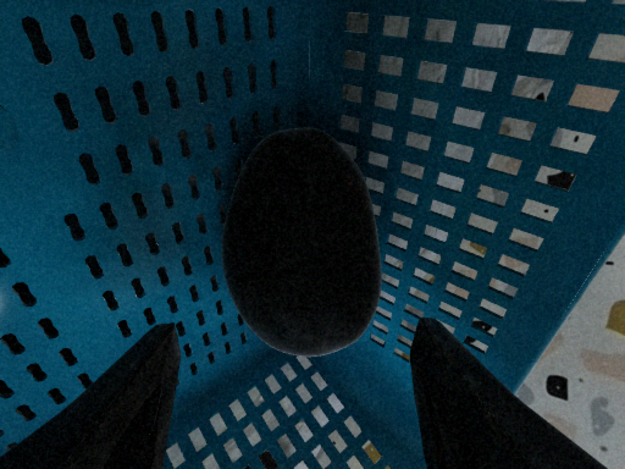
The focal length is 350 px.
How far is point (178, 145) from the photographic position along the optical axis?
0.107m

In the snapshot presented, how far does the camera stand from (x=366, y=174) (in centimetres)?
13.3

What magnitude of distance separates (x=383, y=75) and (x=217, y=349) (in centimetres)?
13.9

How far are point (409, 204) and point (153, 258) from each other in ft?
0.306

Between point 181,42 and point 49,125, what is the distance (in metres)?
0.039

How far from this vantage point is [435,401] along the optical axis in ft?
0.302

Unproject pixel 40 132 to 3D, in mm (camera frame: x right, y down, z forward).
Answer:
(-65, -24, 83)

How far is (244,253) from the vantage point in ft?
0.377

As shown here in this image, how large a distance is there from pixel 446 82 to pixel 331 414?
0.158 meters

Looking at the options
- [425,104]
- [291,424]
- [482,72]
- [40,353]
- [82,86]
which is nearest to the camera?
[82,86]

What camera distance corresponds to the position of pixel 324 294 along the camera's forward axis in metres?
0.114

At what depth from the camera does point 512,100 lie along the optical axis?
0.304 feet

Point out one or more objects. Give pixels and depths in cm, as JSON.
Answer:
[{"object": "black avocado", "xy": [289, 272], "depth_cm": 11.2}, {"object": "turquoise plastic basket", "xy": [380, 398], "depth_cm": 18.3}]

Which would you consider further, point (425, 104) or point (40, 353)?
point (425, 104)

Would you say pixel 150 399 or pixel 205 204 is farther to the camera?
pixel 205 204

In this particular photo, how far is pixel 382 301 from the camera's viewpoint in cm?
16.1

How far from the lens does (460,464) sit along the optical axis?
0.277 feet

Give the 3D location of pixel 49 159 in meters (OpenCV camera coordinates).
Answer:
(-0.066, -0.019, 0.087)
